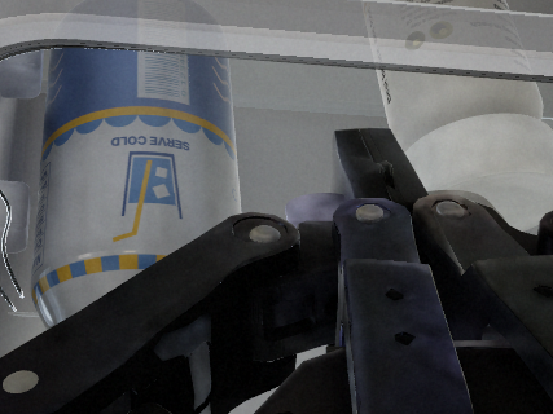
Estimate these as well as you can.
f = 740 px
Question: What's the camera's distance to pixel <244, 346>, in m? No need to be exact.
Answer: Estimated at 0.12 m.

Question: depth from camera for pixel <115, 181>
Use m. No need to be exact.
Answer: Maybe 0.21 m.

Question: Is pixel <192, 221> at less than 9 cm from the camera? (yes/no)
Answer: No

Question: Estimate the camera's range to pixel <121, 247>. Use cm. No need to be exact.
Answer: 20 cm from the camera.

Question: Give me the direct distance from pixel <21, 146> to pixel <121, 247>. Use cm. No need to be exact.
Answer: Just about 11 cm.

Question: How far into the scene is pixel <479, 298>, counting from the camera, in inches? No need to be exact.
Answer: Pixel <479, 298> sits about 4 in away.

